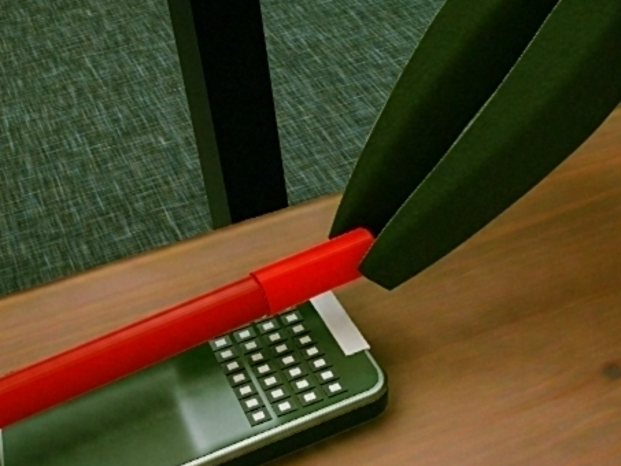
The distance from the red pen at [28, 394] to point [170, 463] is 3.9 centimetres.
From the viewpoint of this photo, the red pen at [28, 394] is 25.0 centimetres away.
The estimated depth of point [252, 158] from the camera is 80.5 centimetres.
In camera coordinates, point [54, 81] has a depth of 203.0 centimetres.
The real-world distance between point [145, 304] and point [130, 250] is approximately 126.9 centimetres.
